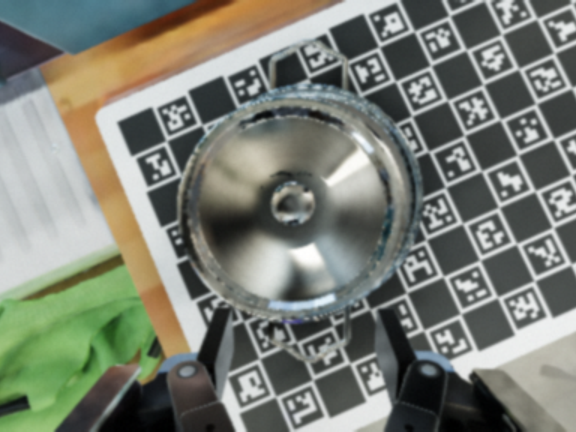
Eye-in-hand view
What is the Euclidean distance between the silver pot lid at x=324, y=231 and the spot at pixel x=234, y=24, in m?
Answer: Around 0.155 metres, point to point.
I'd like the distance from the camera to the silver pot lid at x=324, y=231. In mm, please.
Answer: 176 millimetres, roughly.
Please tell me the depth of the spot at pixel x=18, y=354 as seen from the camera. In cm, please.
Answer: The depth is 32.2 centimetres.
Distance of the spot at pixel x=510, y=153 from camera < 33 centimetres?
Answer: yes
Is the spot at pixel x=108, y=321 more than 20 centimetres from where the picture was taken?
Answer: yes
